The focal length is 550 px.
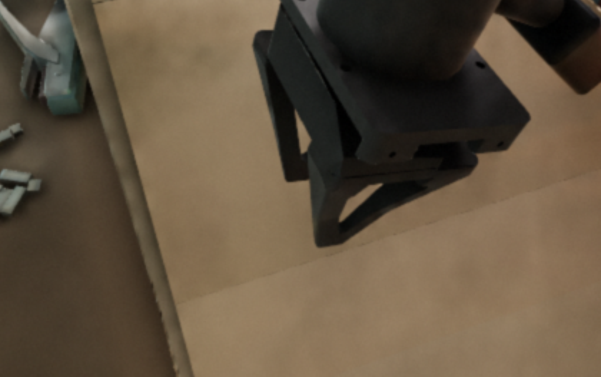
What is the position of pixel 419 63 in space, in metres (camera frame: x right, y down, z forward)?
(0.038, -0.040, 0.185)

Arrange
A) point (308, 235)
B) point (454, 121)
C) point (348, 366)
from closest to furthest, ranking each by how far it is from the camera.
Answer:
point (454, 121) < point (348, 366) < point (308, 235)

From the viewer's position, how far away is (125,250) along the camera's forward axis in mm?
386

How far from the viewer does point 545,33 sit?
228 millimetres

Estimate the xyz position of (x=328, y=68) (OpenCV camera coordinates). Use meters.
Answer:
(0.009, -0.039, 0.186)

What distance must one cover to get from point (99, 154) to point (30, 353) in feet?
0.551

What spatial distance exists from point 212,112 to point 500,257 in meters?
0.217

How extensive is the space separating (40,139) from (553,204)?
0.388m

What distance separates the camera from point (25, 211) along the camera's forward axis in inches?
15.98

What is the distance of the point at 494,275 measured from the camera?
326mm

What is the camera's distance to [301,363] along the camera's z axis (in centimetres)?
29.3

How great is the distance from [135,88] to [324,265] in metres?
0.199

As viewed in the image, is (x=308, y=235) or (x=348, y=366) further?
(x=308, y=235)

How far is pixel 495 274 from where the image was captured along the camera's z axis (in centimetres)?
32.7

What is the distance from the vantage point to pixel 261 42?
234 millimetres

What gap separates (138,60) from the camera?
16.86 inches

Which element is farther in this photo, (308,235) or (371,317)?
(308,235)

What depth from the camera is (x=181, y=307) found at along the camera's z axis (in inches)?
12.33

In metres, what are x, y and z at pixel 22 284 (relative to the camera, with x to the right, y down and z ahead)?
(-0.192, 0.066, 0.368)

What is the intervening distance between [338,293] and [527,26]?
0.167 m

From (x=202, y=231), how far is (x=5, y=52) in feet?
1.023

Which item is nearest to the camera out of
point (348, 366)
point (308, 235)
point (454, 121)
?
point (454, 121)
